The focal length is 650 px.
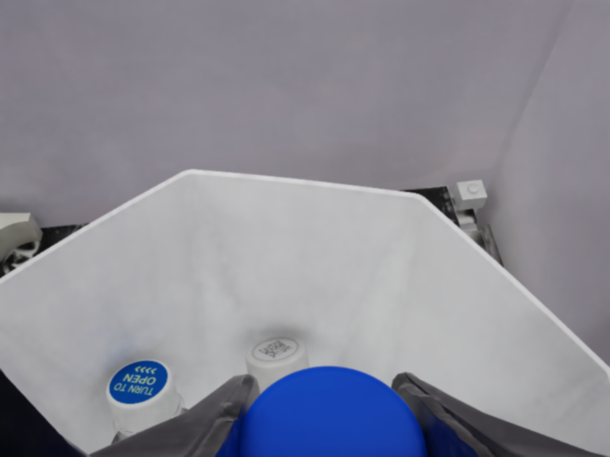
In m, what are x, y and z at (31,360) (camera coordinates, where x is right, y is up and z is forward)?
(-0.105, -0.051, 0.248)

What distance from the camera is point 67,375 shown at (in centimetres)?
27.3

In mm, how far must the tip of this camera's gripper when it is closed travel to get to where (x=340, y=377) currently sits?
24

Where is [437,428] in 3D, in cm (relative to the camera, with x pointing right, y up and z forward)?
(2.0, -2.9, 9.6)

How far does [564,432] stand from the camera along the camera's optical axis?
226 mm

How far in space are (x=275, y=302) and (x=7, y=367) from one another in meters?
0.121

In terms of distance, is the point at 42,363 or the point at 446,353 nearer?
the point at 42,363

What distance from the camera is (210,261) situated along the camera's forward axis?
28.4 centimetres

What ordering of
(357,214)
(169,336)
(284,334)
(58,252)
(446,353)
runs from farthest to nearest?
(284,334), (169,336), (446,353), (357,214), (58,252)

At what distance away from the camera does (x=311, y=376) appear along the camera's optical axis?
0.108 metres

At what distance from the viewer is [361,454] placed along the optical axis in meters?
0.099

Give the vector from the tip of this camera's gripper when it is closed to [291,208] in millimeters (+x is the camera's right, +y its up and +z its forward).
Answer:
(-9, 35, 119)

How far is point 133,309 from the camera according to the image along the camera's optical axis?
275 mm

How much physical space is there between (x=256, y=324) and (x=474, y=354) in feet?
0.384

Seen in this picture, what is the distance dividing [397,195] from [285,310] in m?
0.105

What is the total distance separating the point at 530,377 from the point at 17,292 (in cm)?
18.4

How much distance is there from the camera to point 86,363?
0.278 m

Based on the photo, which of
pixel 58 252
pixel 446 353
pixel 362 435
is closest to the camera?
pixel 362 435

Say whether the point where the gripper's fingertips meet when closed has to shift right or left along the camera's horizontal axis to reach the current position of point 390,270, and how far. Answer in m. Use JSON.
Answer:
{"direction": "right", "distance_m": 0.032}

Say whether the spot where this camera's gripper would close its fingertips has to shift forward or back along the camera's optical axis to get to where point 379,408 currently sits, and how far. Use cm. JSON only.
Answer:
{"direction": "back", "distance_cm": 2.7}

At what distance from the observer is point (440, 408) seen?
0.101 metres

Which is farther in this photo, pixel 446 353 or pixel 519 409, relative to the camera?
pixel 446 353

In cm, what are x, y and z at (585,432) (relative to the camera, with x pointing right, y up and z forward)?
(9.2, -6.6, 21.2)

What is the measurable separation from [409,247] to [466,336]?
4.2 centimetres

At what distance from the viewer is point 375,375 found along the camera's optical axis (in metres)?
0.345

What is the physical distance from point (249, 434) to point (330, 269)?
182 mm
